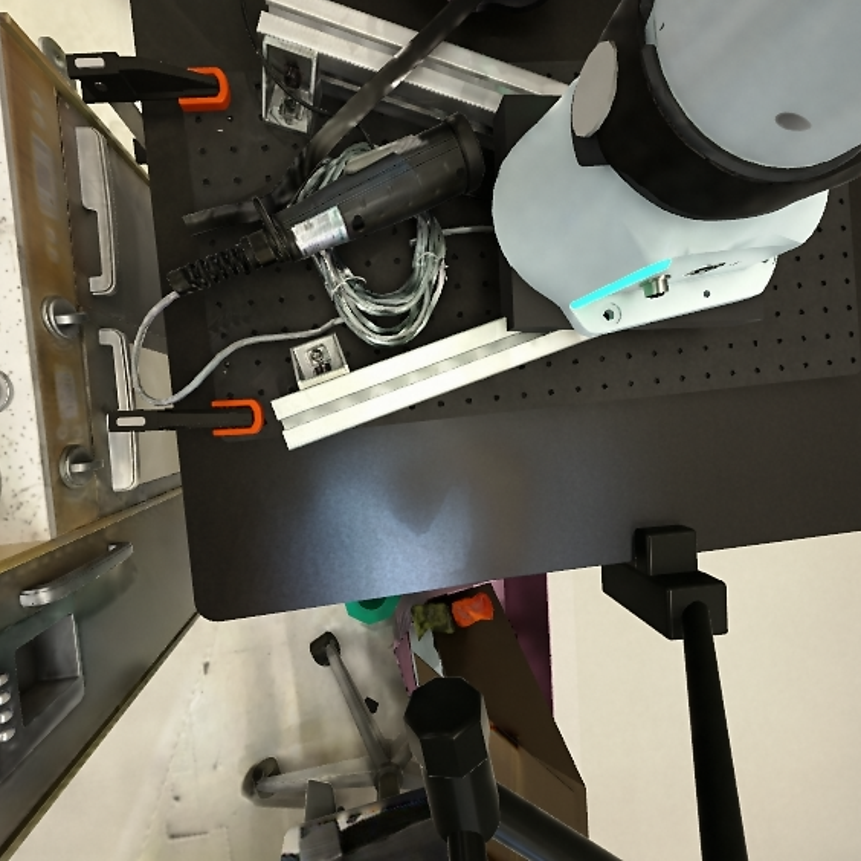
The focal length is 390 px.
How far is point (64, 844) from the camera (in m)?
1.01
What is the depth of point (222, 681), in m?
1.03
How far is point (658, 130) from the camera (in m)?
0.16
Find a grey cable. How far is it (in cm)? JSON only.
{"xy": [338, 283], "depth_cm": 31.8}
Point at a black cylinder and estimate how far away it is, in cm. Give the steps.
Location: (408, 188)
Opposite edges: (168, 276), (479, 146)
Size in the image = √((479 − 168)² + (276 − 146)²) = 337 px
Physical size ≈ 24.7 cm
Distance = focal length × physical size ÷ size in the image = 390 × 24.7 ÷ 337 = 28.6 cm
